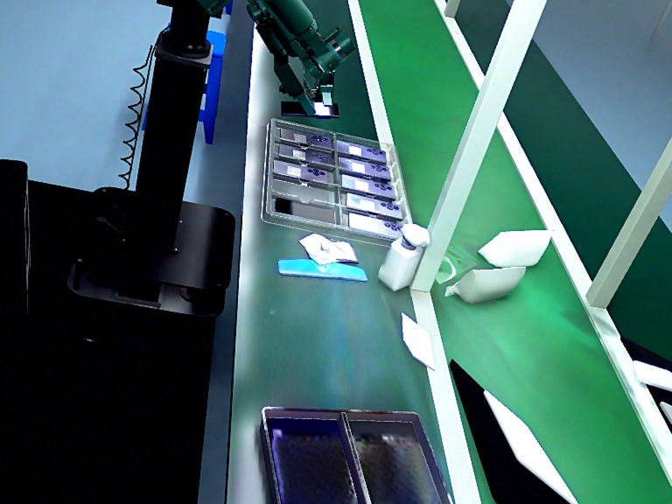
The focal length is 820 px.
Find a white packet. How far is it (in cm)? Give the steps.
Pixel: (479, 283)
Edge pixels: (446, 288), (517, 283)
Size in the image = √((517 - 446)² + (288 - 283)²) = 71 px
Real size ≈ 19.2 cm
Depth = focal length × real size / size in the image = 820 × 19.2 / 71 = 221.7 cm
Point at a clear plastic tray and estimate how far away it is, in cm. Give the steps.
Pixel: (310, 189)
Edge pixels: (264, 169), (407, 198)
Size in the image = √((407 - 264)² + (198 - 169)²) = 146 px
Real size ≈ 42.6 cm
Depth = focal length × real size / size in the image = 820 × 42.6 / 146 = 239.3 cm
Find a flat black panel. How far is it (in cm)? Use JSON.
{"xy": [514, 488], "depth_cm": 157.9}
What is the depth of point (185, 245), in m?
2.592
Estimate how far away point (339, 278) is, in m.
2.015
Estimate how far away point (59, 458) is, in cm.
228.2
